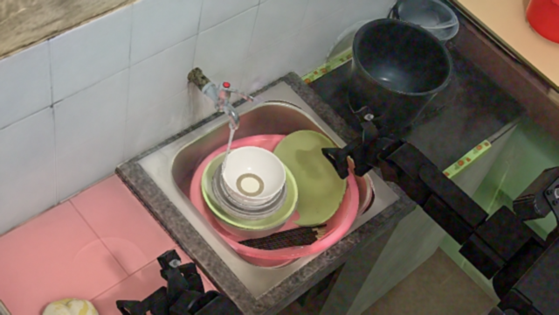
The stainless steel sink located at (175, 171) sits 6 feet from the camera.
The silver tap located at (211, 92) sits 5 feet from the camera.
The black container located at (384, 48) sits 6 feet from the camera.
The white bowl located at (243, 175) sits 6 feet from the camera.
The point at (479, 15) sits 7 feet from the camera.
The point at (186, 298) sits 4 feet from the camera.
